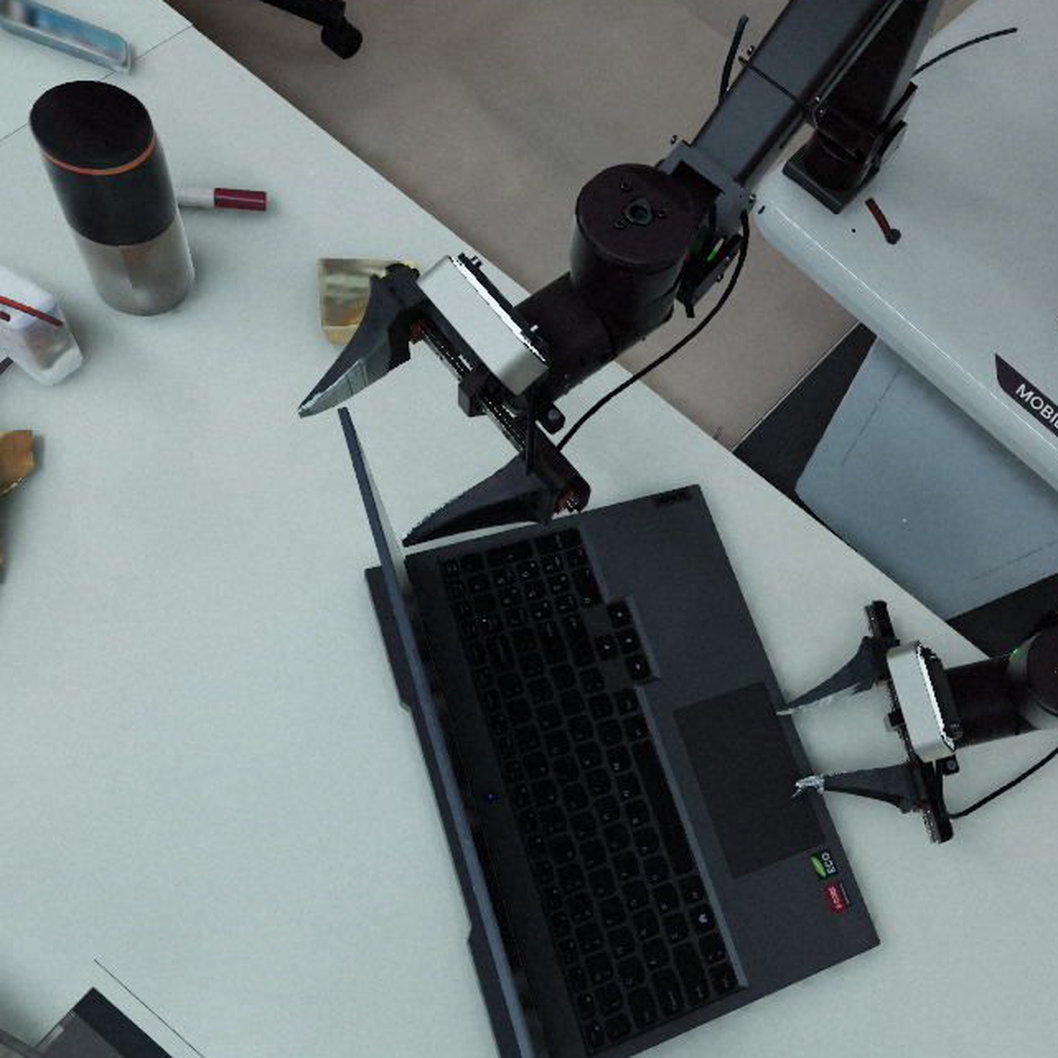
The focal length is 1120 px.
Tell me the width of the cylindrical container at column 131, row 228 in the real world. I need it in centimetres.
~7.6 cm
